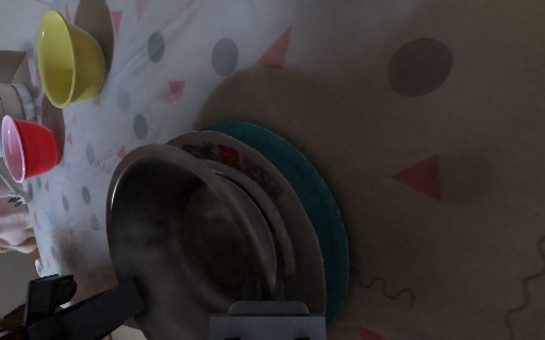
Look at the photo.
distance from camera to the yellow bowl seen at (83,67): 27.7 cm.
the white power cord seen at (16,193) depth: 53.8 cm.
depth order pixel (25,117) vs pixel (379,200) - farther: Pixel (25,117).
